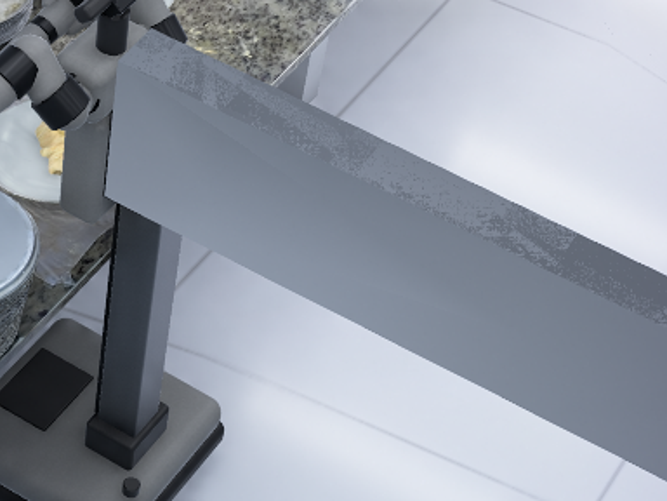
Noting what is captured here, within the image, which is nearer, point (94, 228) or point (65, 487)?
point (94, 228)

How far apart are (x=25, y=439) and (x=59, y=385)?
172 millimetres

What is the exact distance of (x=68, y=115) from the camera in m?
3.754

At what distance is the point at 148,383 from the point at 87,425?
206mm

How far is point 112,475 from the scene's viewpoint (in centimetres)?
454.2

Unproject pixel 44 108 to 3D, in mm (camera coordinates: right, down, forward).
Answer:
(-536, -262, 3749)

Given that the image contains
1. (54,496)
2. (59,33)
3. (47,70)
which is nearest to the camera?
(47,70)

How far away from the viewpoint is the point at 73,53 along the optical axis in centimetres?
382.7

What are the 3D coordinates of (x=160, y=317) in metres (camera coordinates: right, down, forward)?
(-0.366, 0.142, 4.286)

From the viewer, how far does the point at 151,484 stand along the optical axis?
455.5cm

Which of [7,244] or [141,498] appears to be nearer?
[7,244]

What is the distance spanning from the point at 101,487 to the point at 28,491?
16.3 centimetres

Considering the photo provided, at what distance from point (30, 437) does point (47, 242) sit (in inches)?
23.67

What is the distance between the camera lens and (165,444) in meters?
4.625

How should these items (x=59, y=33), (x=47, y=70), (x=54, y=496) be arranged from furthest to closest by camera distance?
(x=54, y=496), (x=59, y=33), (x=47, y=70)

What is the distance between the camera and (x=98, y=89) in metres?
3.815

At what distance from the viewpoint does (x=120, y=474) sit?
4549mm

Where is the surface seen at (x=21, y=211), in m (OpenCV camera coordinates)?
(-0.602, -0.075, 3.906)

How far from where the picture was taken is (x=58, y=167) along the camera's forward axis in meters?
4.307

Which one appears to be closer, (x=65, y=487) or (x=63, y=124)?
(x=63, y=124)

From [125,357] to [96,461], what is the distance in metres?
0.338

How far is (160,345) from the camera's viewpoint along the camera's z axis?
437.4 centimetres

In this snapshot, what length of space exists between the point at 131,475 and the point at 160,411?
15.9 cm
